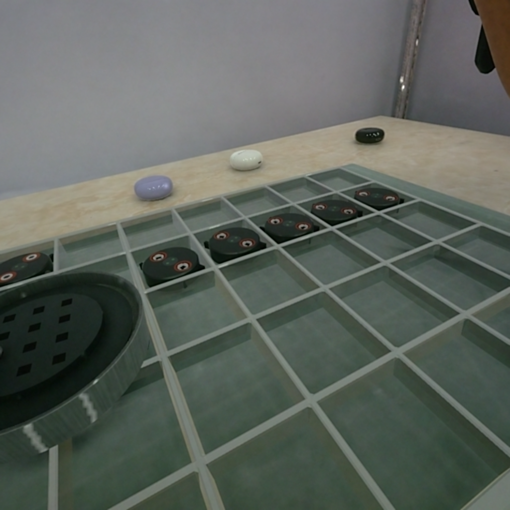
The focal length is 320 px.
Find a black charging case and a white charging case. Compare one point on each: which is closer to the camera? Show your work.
Black charging case: pixel (374, 135), depth ≈ 53.8 cm
White charging case: pixel (250, 156), depth ≈ 47.6 cm
Depths: 47.6 < 53.8
Answer: white charging case
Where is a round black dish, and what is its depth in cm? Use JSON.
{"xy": [63, 428], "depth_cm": 13.7}
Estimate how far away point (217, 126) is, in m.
0.58
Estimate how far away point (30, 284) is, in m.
0.21
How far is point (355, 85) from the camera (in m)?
0.68
